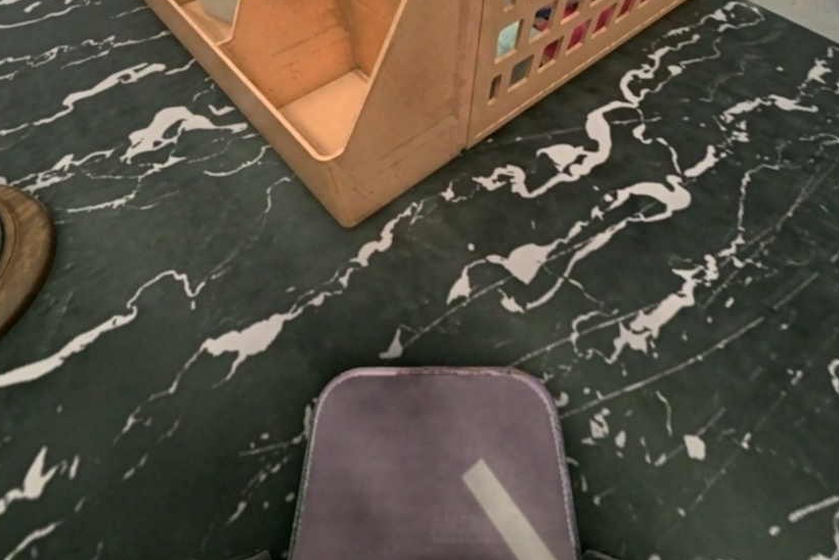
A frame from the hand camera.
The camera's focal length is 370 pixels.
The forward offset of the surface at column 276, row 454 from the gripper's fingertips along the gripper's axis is 20 millimetres.
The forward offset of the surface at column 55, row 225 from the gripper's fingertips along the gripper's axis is 75 millimetres.
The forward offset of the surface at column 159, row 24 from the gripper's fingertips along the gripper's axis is 170 millimetres.
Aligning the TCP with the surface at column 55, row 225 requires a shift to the left.
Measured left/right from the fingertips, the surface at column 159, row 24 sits 170 millimetres to the left.
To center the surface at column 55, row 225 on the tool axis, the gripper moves 162 millimetres to the left and 74 millimetres up.
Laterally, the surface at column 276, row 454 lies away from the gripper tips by 49 millimetres to the left.
